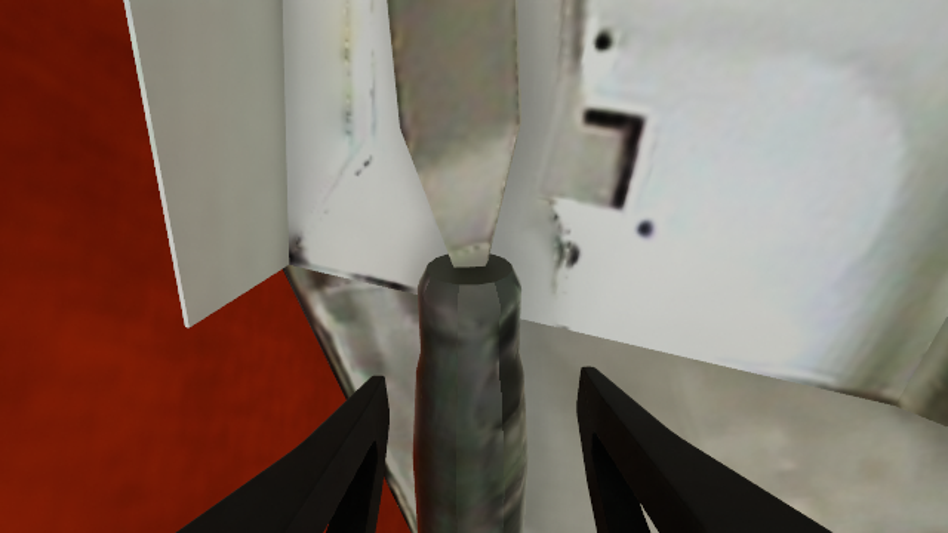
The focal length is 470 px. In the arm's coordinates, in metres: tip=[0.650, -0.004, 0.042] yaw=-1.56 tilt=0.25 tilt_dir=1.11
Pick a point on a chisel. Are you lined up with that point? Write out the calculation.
Chisel: pixel (433, 88)
Where the gripper would land: (485, 380)
Error right in the image ~ -0.013 m
Error up in the image ~ 0.068 m
Image right, in the arm's axes = (cos(yaw), sin(yaw)) = (cos(-1.56), sin(-1.56)) = (0.011, -1.000)
Image up, in the arm's axes = (-sin(yaw), cos(yaw)) = (1.000, 0.011)
Move = error right * image right + error up * image up = -0.013 * (0.011, -1.000) + 0.068 * (1.000, 0.011) = (0.068, 0.014) m
New position = tip + move = (0.650, -0.004) + (0.068, 0.014) = (0.718, 0.010) m
Distance to move = sqrt(0.068**2 + 0.014**2) = 0.069 m
Lined up (within 0.02 m)? 0.069 >= 0.02, so no
